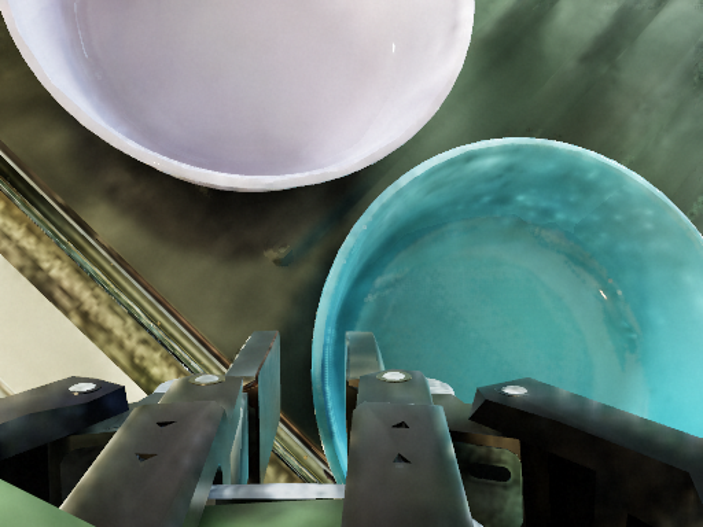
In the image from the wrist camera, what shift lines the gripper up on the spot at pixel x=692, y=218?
It needs 12.5 cm to the right and 3.0 cm up.

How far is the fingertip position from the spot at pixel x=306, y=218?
roughly 5.6 cm

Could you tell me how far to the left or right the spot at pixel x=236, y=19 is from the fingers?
Maybe 2.6 cm to the left.

